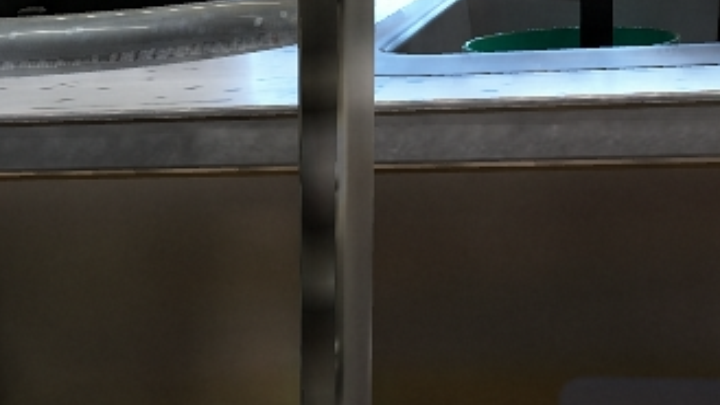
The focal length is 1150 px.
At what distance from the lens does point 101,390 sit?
212 mm

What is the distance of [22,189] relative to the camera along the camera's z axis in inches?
8.06

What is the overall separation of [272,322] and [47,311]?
4.2 centimetres

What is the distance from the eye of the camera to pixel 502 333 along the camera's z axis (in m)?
0.193

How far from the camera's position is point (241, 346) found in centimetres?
20.4

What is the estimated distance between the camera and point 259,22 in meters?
0.265

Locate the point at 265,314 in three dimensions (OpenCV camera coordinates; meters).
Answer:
(-0.016, 0.019, 0.201)

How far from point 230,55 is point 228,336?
8.1 centimetres

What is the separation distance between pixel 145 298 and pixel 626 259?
84mm

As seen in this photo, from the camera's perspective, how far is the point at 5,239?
0.683ft

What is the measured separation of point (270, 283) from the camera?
0.199 metres

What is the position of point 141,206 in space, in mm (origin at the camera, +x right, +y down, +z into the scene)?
(-38, 1, 201)

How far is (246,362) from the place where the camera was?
20.4 cm

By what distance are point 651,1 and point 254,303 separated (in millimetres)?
213

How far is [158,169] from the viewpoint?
200 millimetres

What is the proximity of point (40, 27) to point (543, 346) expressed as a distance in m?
0.133

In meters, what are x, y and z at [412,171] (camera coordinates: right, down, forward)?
(0.009, -0.005, 0.188)
